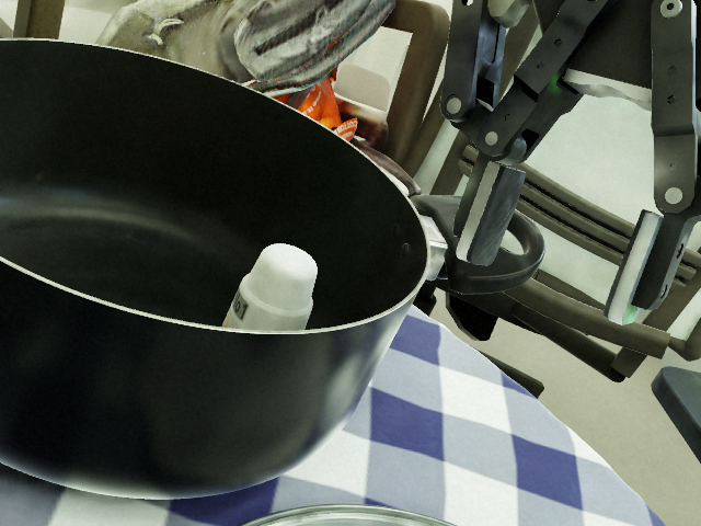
<question>Determine whether the spot at (57, 149) is positioned farther from the camera than the spot at (420, 65).</question>
<answer>no</answer>
<question>Could you estimate how far the spot at (406, 87) is from the camera?</question>
<answer>1154 mm</answer>
<question>Depth ordering question: the spot at (492, 423) in front of the spot at (478, 67) relative to the camera?</question>
<answer>no</answer>
<question>Tell me the distance from the viewpoint to the spot at (96, 105).</question>
<answer>490 mm</answer>
<question>What depth would a depth sensor at the camera report for the spot at (206, 407)?</question>
<answer>318 mm</answer>
